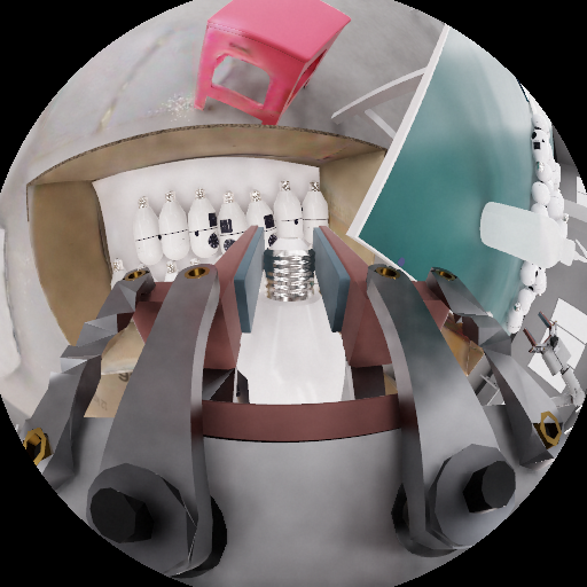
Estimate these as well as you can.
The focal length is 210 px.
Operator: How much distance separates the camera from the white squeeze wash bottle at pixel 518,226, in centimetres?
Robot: About 15.9 centimetres from the camera.
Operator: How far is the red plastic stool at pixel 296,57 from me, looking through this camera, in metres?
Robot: It's about 0.240 metres away.
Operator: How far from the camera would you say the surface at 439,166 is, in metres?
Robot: Close to 0.165 metres.
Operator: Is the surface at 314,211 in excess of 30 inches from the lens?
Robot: no
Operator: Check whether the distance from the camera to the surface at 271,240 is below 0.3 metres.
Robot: no
